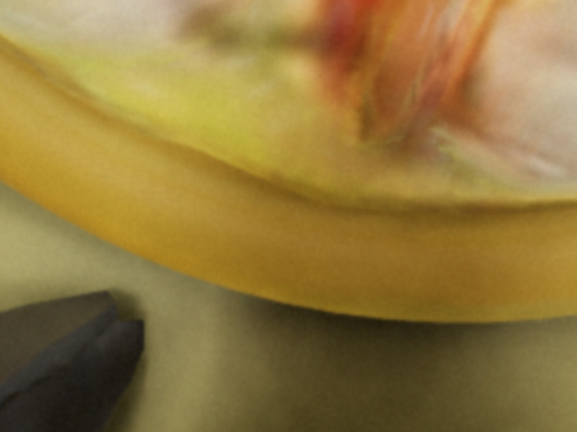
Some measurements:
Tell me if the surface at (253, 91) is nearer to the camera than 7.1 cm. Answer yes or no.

No.

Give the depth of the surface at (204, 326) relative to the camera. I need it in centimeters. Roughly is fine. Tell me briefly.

Around 14 cm.

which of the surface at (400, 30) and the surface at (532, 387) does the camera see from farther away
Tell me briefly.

It's the surface at (532, 387).

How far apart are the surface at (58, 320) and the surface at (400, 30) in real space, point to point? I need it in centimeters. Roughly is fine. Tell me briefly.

About 5 cm apart.

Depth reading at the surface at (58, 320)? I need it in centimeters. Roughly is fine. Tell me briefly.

Roughly 12 cm from the viewpoint.

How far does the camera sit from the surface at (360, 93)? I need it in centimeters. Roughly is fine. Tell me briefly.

The depth is 11 cm.

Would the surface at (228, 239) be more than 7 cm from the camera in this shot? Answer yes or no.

Yes.

